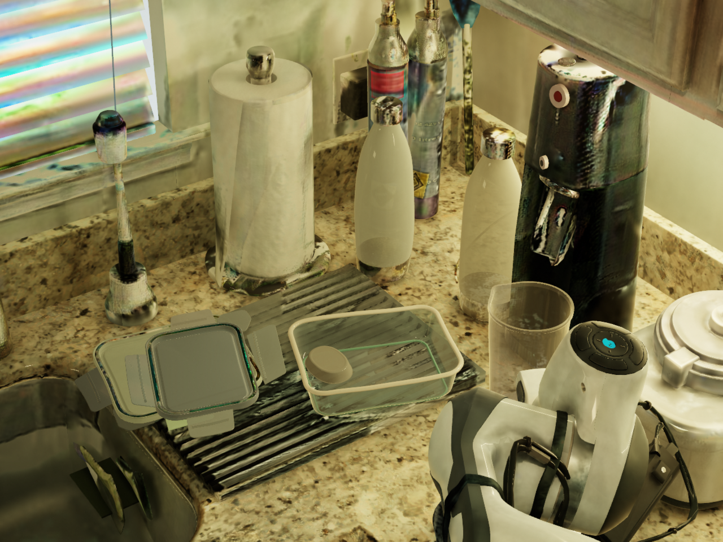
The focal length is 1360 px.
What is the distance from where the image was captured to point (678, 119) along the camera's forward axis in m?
1.847

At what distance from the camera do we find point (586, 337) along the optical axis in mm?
1182

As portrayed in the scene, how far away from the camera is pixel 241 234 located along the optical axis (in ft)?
6.310

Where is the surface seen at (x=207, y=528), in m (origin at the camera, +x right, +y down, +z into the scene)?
(-0.176, 0.296, 1.555)

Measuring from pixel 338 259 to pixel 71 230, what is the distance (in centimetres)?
39.6

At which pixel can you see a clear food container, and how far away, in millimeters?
(366, 336), 1812 millimeters

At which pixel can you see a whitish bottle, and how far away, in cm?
(378,181), 186.8 cm

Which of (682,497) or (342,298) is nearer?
(682,497)

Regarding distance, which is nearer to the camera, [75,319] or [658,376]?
[658,376]

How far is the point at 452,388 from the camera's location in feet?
5.730

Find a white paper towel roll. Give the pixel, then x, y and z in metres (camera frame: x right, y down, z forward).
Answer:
(275, 183), at (-0.119, -0.120, 1.871)

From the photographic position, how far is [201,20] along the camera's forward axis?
73.82 inches

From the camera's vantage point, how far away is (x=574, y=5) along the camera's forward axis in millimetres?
1456

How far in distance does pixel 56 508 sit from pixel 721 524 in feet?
2.997

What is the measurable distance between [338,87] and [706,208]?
1.916 feet

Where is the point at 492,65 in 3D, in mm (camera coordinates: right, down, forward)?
(207, -326, 2151)

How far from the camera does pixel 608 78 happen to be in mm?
1577

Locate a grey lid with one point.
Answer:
[204,371]

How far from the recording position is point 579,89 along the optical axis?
1580 millimetres

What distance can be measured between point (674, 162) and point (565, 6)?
483 millimetres

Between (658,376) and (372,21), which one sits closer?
(658,376)
